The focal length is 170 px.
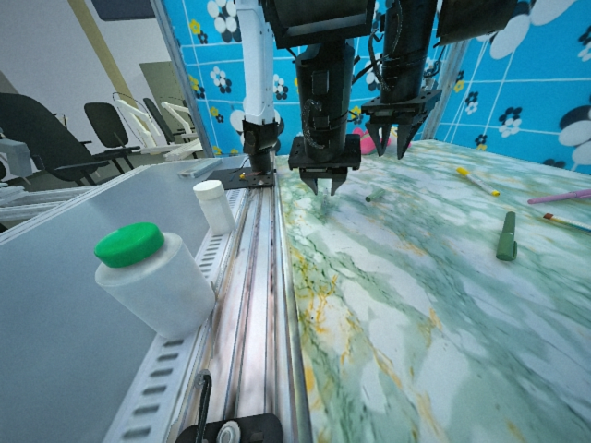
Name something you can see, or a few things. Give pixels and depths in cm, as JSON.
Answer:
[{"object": "white bottle", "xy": [219, 211], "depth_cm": 27.6}, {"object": "dark green pen cap", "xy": [507, 247], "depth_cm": 21.7}, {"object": "grey case", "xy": [194, 173], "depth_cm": 54.5}]

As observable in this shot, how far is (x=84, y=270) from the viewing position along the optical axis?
0.26 m

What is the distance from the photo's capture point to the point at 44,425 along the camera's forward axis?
12.7 centimetres

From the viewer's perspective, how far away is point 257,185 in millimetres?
454

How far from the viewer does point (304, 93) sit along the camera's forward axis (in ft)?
0.58

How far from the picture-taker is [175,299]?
0.15 metres

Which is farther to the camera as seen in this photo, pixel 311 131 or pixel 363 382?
pixel 311 131

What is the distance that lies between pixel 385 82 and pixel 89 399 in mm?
484

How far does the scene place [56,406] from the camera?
0.14m

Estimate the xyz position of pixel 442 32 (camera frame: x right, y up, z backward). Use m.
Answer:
(0.176, 0.225, -0.204)

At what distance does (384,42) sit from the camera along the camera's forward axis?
241 millimetres

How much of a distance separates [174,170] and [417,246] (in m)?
0.79

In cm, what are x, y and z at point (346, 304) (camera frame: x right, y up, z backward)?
(5.6, -9.1, -18.8)

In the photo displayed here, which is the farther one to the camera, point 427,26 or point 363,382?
point 427,26

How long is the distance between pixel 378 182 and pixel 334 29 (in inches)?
13.95

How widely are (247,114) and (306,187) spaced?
22.4 centimetres

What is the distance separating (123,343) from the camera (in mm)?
169

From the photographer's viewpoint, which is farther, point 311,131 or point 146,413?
point 311,131
